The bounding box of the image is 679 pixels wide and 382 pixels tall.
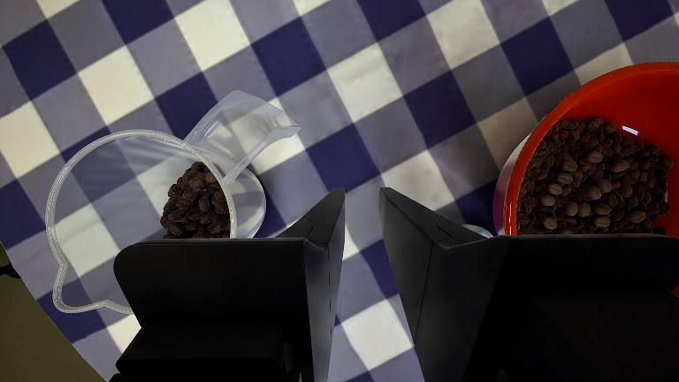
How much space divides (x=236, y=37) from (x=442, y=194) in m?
0.193

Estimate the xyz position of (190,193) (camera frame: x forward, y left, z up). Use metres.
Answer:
(0.167, 0.094, -0.001)

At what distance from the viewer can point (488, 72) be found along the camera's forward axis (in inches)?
7.76

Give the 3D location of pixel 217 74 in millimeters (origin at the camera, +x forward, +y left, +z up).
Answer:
(197, 90, 86)

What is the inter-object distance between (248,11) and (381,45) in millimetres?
100

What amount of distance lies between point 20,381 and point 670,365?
1711 millimetres

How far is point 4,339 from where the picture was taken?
0.985 meters

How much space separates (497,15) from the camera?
0.194m

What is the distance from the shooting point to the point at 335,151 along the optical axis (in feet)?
0.658

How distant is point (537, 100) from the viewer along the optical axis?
19.9 centimetres

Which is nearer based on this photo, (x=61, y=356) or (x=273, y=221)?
(x=273, y=221)

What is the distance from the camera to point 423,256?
67mm

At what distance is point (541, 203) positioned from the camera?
0.186 m

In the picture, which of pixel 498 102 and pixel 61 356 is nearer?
pixel 498 102

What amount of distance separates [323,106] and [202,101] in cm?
9.0

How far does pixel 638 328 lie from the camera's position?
3.5cm
